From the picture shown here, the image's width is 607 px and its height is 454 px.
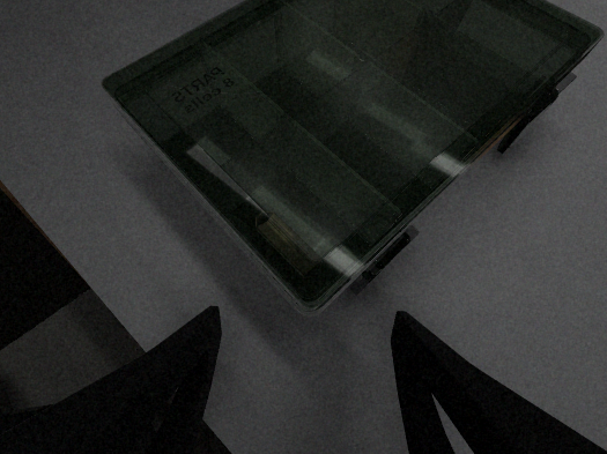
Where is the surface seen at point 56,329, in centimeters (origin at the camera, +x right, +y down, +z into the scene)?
(-41.5, 17.5, 52.5)

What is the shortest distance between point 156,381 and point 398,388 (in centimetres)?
7.2

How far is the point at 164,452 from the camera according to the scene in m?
0.084

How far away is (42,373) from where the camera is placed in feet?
1.633

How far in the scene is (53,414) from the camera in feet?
0.177

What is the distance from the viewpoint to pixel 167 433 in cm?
8.7

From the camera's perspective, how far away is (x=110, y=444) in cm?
5.2

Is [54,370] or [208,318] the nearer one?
[208,318]

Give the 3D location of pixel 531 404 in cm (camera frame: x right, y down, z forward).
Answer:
(4.2, 3.3, 6.0)

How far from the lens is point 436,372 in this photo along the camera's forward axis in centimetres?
7.5

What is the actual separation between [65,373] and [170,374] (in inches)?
23.01

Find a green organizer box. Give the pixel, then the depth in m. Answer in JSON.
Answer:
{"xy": [376, 65], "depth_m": 0.145}

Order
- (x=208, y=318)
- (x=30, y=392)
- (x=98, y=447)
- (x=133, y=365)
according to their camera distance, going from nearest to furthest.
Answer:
(x=98, y=447)
(x=133, y=365)
(x=208, y=318)
(x=30, y=392)

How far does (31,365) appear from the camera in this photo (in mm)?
502

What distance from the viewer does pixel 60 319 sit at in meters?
0.533

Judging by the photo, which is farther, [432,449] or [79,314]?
[79,314]

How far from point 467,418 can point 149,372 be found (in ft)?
0.212

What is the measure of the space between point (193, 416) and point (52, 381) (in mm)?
576
